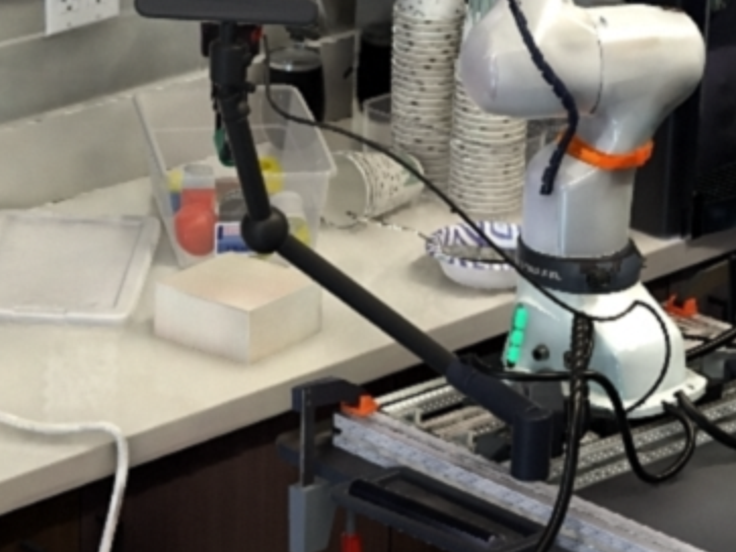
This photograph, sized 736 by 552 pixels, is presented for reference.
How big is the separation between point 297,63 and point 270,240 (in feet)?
3.379

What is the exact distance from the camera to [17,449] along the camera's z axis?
12.470 ft

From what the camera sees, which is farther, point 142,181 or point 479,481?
point 142,181

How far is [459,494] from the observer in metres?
3.701

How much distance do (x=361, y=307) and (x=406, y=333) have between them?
0.184ft

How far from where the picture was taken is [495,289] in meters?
4.268

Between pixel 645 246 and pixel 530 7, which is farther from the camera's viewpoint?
pixel 645 246

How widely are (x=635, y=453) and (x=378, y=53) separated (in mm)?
1089

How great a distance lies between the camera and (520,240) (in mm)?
3878

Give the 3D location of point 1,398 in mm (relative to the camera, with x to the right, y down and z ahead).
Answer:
(-386, 129, 3924)

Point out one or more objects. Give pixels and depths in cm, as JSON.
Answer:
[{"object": "white translucent bin lid", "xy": [31, 264], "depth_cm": 427.5}]

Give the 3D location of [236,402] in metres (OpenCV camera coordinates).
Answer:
(-0.139, 0.134, 3.945)

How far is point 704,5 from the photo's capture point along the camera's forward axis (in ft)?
14.240

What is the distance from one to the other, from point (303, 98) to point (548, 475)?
1085 millimetres

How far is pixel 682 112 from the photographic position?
4372 millimetres

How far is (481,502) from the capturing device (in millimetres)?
3682

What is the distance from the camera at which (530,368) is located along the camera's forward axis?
387.9cm
